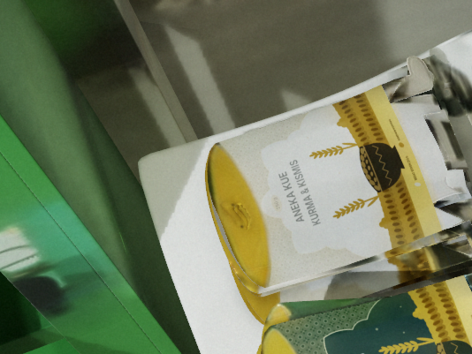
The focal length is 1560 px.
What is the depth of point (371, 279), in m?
1.393
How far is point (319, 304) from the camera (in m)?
1.284
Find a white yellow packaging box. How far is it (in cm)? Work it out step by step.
Location: (370, 175)
Edge pixels: (222, 237), (457, 141)
Apparent size = sqrt((457 - 222)^2 + (237 - 141)^2) = 254 px
True size ≈ 22.8 cm
Depth = focal length * true size / apparent size = 1560 * 22.8 / 254 = 140.0 cm
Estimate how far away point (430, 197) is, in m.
1.382
